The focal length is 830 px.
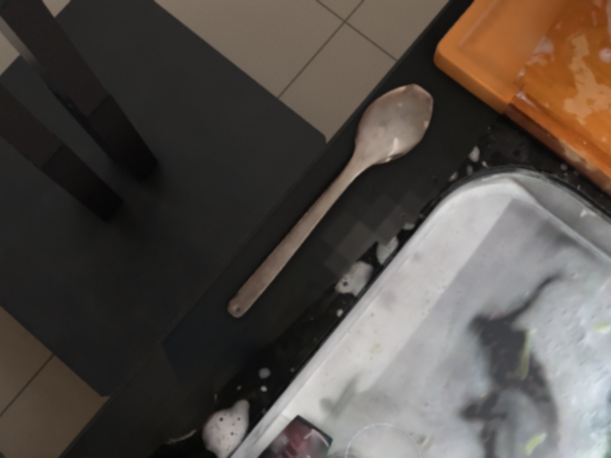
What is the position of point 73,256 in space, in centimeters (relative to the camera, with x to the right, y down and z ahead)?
(-41.1, 4.8, 147.7)

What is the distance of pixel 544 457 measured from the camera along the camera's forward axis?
2.844 ft

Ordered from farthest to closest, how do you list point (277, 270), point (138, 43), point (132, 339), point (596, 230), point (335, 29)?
point (335, 29) > point (138, 43) > point (132, 339) > point (596, 230) > point (277, 270)

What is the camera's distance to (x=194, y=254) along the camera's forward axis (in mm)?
1474

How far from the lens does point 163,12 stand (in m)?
1.56

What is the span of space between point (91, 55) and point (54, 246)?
14.35 inches

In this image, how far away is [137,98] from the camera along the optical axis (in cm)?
153.3

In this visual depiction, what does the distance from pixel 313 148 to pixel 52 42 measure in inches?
24.89

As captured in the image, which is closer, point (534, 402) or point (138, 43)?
point (534, 402)

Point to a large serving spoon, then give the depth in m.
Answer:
(389, 123), 0.820 m

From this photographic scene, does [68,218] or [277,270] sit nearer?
[277,270]

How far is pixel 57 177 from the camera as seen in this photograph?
1205mm

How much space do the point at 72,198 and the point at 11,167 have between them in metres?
0.13

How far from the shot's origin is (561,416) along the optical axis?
87.5cm

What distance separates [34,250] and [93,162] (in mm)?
188

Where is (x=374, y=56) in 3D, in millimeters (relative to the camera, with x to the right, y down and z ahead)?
(150, -373, 1809)

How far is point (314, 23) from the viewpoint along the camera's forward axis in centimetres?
182.7

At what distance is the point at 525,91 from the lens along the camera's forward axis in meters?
0.81
